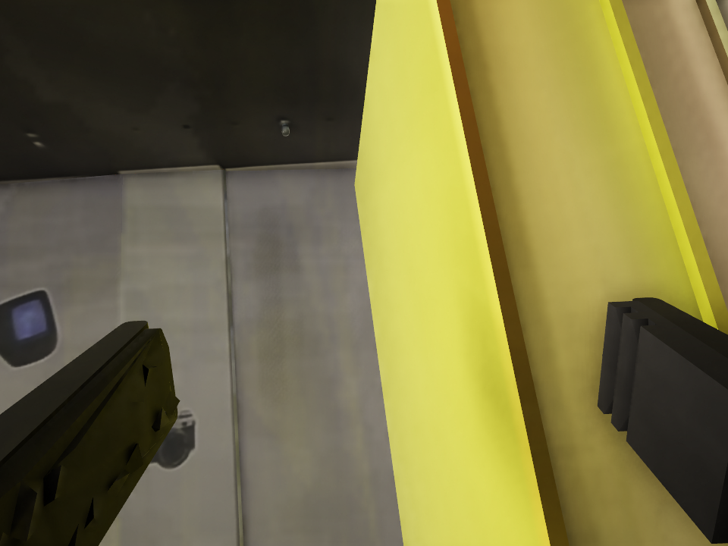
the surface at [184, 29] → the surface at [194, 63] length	1 inch
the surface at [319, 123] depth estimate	13 inches
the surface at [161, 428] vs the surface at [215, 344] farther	The surface at [215, 344]
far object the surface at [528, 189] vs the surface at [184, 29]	The surface at [184, 29]
